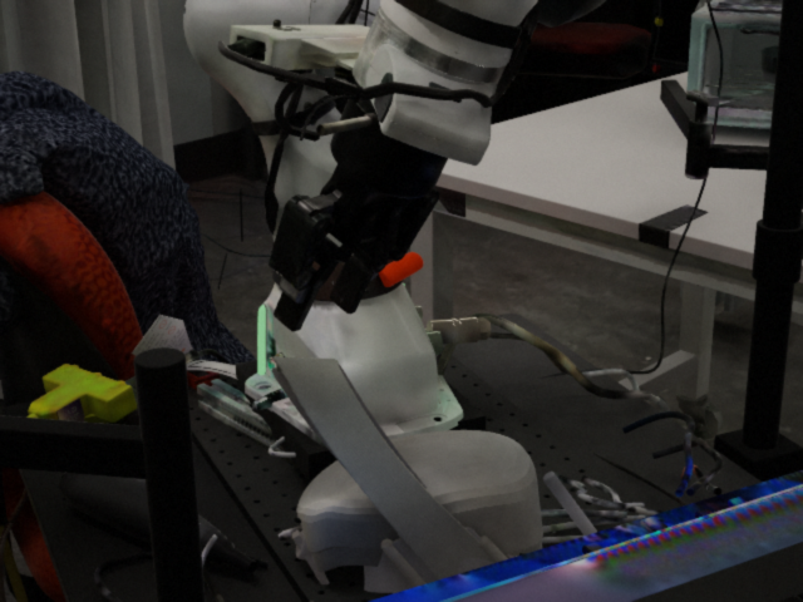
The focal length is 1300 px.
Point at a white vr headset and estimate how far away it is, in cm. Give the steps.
Location: (378, 506)
Edges: (317, 476), (534, 466)
Size in the image = √((534 - 317)² + (476 - 466)²) = 217 px
Real size ≈ 17.0 cm
Distance from the camera = focal length · real size / size in the image = 1300 · 17.0 / 217 = 101.8 cm
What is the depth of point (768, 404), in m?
1.193
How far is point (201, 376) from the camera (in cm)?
133.0
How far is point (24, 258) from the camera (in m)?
1.309
